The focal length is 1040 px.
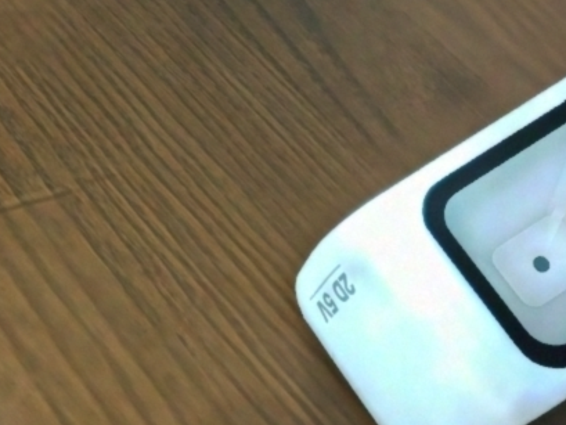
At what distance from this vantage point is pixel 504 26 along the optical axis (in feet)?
1.669

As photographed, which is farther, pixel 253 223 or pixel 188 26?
pixel 188 26

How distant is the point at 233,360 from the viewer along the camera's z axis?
38.2 centimetres

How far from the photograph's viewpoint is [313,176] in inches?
17.09

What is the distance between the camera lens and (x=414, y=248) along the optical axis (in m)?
0.356

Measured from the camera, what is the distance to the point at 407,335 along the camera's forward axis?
0.353 m

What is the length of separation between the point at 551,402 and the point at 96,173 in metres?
0.184

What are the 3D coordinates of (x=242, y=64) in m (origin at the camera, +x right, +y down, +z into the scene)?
(-0.018, -0.063, 0.452)

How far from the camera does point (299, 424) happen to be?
1.238 ft

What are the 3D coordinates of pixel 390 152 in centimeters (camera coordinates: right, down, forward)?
(4.4, -2.5, 45.2)

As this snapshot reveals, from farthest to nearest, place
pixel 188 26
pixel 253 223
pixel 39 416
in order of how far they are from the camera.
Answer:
pixel 188 26, pixel 253 223, pixel 39 416

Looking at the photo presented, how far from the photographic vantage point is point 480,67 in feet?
1.613

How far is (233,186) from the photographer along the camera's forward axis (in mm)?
420

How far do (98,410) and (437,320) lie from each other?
119mm

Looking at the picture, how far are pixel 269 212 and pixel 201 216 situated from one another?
28mm

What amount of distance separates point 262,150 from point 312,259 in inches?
2.91

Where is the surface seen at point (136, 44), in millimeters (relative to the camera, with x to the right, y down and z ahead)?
(-62, -70, 441)

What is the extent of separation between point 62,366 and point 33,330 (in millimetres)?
17

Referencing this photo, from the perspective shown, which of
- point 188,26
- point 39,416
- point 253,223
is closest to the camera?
point 39,416

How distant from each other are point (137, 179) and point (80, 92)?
0.045 metres

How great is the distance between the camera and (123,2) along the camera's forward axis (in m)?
0.450
